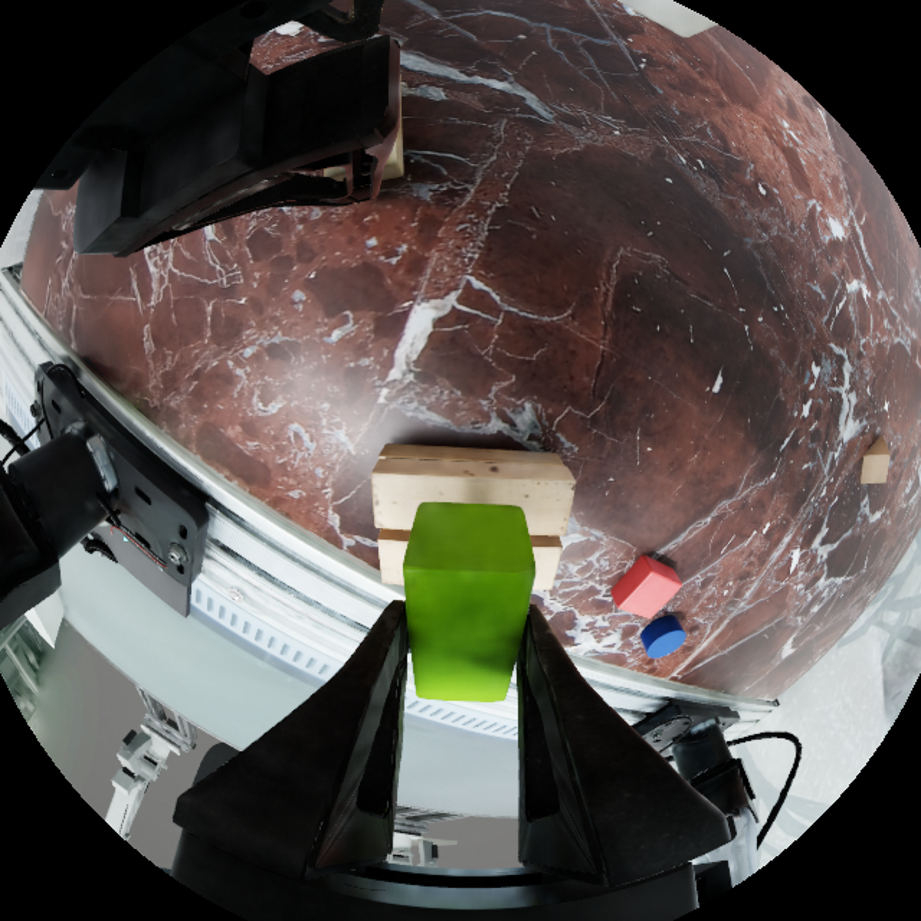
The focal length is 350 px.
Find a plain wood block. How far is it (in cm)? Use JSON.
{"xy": [429, 451], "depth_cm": 14.3}
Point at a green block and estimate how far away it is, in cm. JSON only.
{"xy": [482, 544], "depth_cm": 8.0}
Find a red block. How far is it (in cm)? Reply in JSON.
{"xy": [631, 595], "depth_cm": 16.3}
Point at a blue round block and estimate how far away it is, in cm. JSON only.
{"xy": [669, 631], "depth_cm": 17.9}
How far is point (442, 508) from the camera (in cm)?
9.5
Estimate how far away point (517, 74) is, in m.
0.08
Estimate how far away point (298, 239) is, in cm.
11.4
